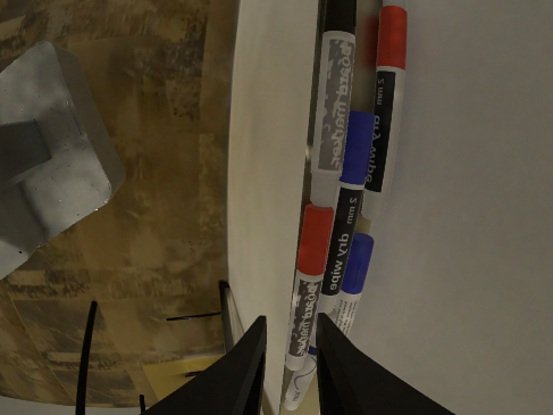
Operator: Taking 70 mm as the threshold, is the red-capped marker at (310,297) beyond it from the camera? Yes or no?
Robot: Yes
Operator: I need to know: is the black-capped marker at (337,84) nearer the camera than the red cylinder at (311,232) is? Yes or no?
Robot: Yes
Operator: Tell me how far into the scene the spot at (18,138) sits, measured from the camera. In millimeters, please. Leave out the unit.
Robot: 399
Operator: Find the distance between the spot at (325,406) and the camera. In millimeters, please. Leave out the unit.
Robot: 76
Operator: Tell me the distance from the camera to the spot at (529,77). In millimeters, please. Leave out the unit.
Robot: 68
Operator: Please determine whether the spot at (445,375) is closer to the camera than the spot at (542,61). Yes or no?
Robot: No
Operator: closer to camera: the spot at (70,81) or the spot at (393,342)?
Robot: spot at (393,342)
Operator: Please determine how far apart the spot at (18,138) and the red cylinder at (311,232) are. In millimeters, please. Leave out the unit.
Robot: 673
